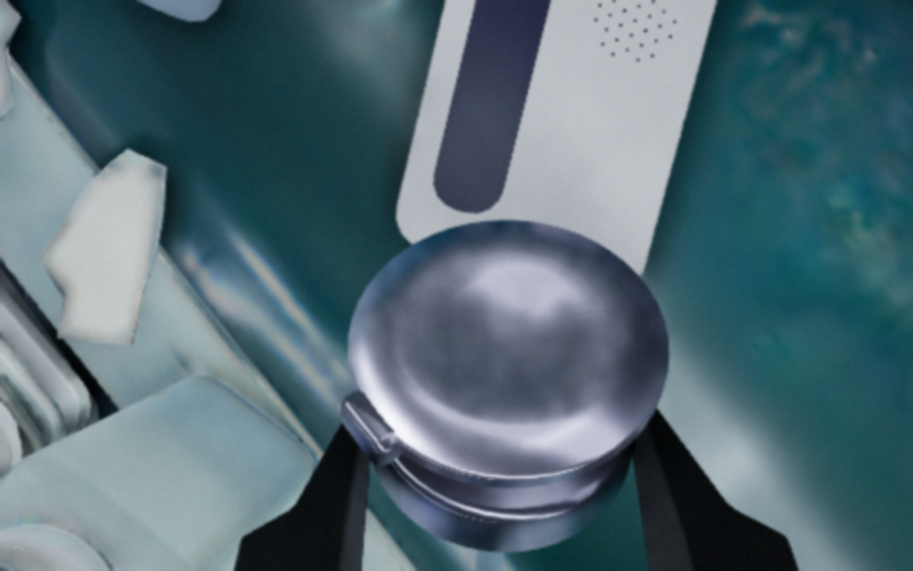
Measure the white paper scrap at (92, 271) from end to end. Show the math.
Physical size: about 6.6 cm
Opposite edges: (74, 340), (125, 150)
Apparent size = sqrt((125 - 74)^2 + (340 - 150)^2) = 197 px
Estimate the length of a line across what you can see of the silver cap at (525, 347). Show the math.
Physical size: about 4.6 cm
Opposite edges: (399, 507), (605, 248)
Apparent size = sqrt((605 - 399)^2 + (507 - 248)^2) = 331 px
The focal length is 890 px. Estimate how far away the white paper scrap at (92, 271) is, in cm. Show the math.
Depth = focal length * physical size / apparent size = 890 * 6.6 / 197 = 29.8 cm
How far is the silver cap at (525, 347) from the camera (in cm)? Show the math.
Depth = focal length * physical size / apparent size = 890 * 4.6 / 331 = 12.4 cm
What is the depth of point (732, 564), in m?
0.101
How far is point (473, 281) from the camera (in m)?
0.123
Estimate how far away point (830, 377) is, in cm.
27.7
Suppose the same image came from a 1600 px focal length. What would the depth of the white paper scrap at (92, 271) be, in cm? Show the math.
Depth = focal length * physical size / apparent size = 1600 * 6.6 / 197 = 53.6 cm
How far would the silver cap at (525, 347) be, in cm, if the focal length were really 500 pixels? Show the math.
Depth = focal length * physical size / apparent size = 500 * 4.6 / 331 = 6.9 cm
